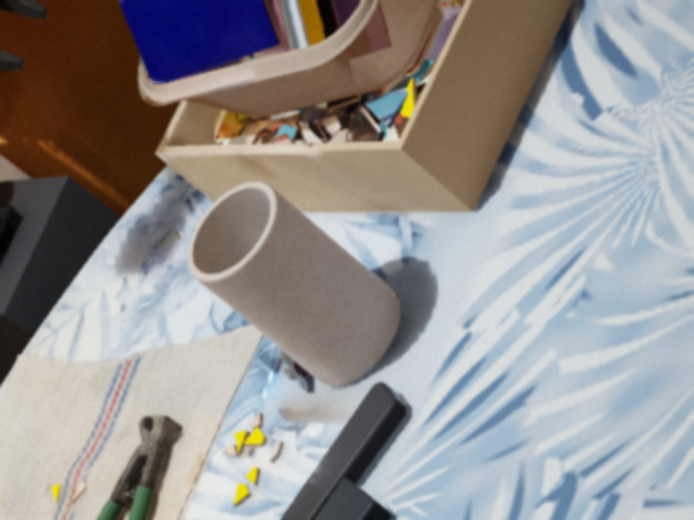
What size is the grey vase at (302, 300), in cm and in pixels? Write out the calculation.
Physical size ~ 16.7 cm
Endpoints: (204, 214), (374, 363)
Size in the image = sqrt((374 - 204)**2 + (363 - 214)**2) = 226 px
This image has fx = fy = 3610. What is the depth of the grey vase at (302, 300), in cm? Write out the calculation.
Distance from the camera = focal length * physical size / size in the image = 3610 * 16.7 / 226 = 266.8 cm
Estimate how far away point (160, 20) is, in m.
2.774
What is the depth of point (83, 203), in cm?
313.3
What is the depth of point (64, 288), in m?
3.122
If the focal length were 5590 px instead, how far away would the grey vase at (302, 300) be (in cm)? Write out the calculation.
Distance from the camera = focal length * physical size / size in the image = 5590 * 16.7 / 226 = 413.1 cm
